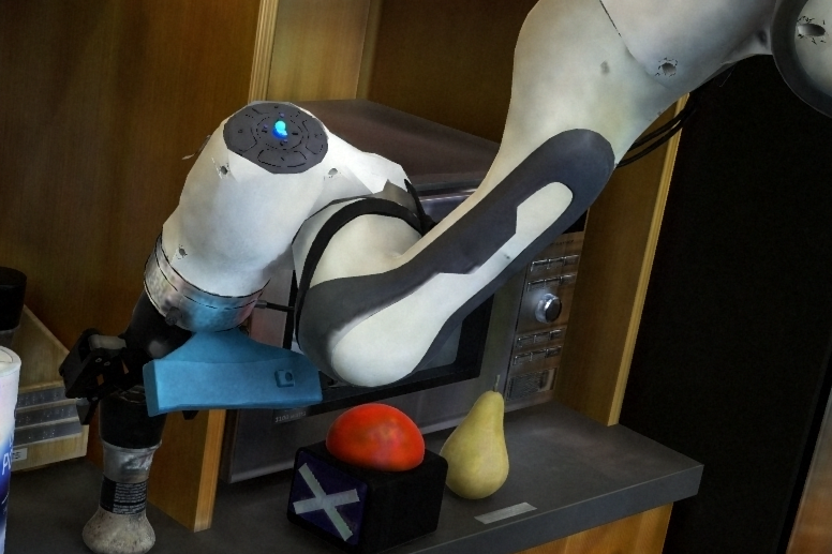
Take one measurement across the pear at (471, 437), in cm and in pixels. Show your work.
True span: about 5.6 cm
Endpoints: (446, 440), (503, 435)
Apparent span = sqrt((503 - 446)^2 + (440 - 435)^2) = 57 px
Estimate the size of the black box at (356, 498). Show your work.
True span: about 13.0 cm
Endpoints: (314, 535), (423, 440)
Apparent span = sqrt((423 - 314)^2 + (535 - 440)^2) = 145 px
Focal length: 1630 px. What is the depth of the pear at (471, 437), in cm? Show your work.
Depth = focal length * true span / apparent span = 1630 * 5.6 / 57 = 160.1 cm
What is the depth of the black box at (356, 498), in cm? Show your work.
Depth = focal length * true span / apparent span = 1630 * 13.0 / 145 = 146.1 cm
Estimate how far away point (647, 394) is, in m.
1.824
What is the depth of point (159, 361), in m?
1.169
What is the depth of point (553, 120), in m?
1.039
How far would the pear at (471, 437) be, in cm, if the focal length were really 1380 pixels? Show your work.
Depth = focal length * true span / apparent span = 1380 * 5.6 / 57 = 135.6 cm
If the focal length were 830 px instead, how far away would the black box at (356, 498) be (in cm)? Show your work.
Depth = focal length * true span / apparent span = 830 * 13.0 / 145 = 74.4 cm
